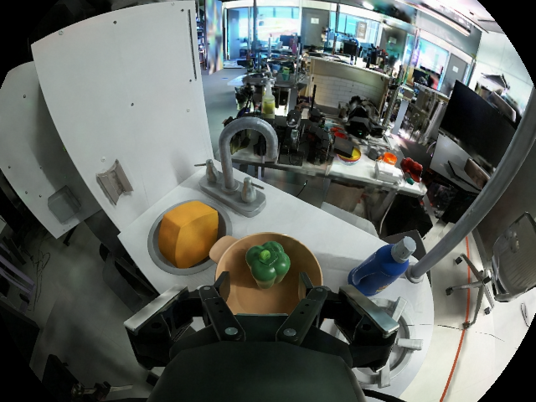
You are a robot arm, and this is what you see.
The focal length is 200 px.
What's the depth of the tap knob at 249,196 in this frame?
~13.9 inches.

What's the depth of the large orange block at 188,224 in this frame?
~11.6 inches.

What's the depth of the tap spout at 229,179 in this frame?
~14.5 inches.

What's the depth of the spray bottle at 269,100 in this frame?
~46.7 inches.

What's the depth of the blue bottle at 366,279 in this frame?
~8.9 inches.

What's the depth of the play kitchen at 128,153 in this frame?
~11.3 inches.

